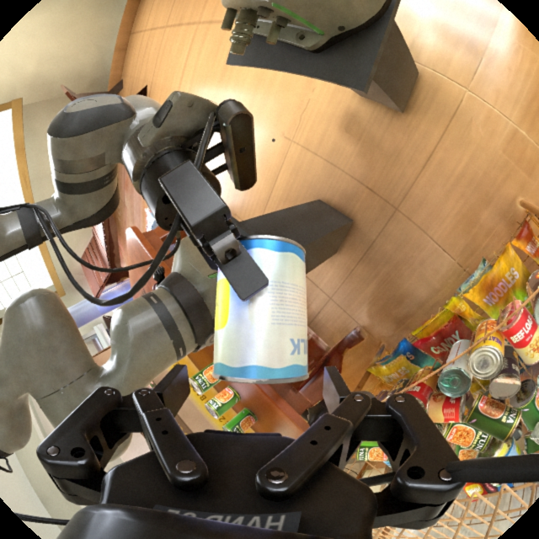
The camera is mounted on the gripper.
which closer to fingertip, the yellow meat can at pixel x=483, y=366 or the surface at x=251, y=62
1. the surface at x=251, y=62 2. the yellow meat can at pixel x=483, y=366
Answer: 2.
Is the tool tip closer to the surface at x=141, y=333 or the surface at x=78, y=163?
1. the surface at x=141, y=333 2. the surface at x=78, y=163
Answer: 1.
